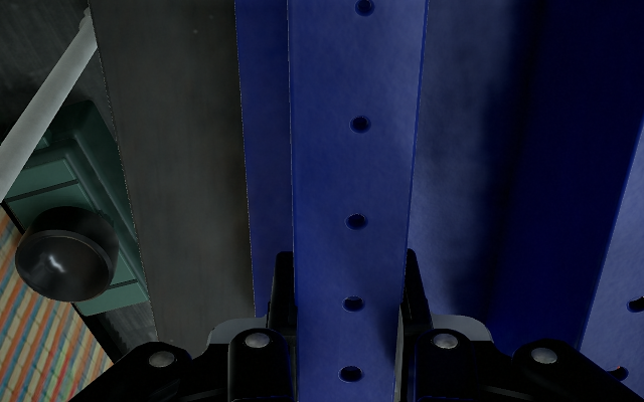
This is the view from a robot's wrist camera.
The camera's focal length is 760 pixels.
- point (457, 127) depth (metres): 0.228
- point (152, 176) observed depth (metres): 0.260
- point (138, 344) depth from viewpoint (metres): 1.657
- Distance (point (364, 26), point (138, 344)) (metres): 1.615
